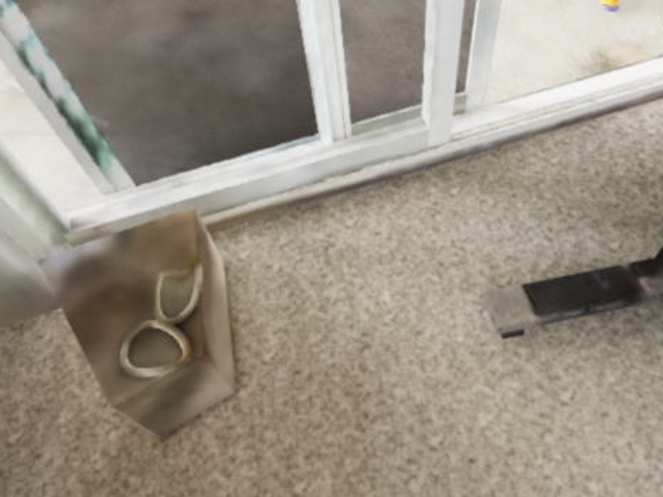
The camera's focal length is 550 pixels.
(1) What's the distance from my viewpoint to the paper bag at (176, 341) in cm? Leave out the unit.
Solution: 88.7
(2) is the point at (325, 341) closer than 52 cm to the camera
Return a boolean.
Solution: false
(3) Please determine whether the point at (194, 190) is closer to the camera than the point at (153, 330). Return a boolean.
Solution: false
